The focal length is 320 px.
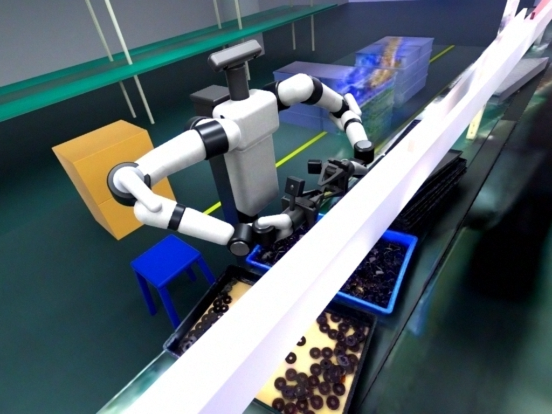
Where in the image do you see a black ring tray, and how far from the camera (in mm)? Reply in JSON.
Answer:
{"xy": [174, 339], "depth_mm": 856}

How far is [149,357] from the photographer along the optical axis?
1.64 metres

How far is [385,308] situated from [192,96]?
34.17 inches

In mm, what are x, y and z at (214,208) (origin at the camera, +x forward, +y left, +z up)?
(2564, 495, -15)

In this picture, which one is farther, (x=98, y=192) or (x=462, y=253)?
(x=98, y=192)

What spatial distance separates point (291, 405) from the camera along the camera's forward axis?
2.331ft

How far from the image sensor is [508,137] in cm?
151.6

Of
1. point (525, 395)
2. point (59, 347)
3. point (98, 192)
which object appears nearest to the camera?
point (525, 395)

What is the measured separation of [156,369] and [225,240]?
15.95 inches

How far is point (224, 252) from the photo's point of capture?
2.17 m

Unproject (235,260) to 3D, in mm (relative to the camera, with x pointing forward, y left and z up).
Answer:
(2098, 270, -355)

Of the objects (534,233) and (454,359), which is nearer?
(454,359)

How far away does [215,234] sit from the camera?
2.395 ft

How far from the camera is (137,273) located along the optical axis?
5.252 feet

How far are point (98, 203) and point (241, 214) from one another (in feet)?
4.65

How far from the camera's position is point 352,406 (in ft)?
2.30

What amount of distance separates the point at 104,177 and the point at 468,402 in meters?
2.24

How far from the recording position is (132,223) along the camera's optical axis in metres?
2.43
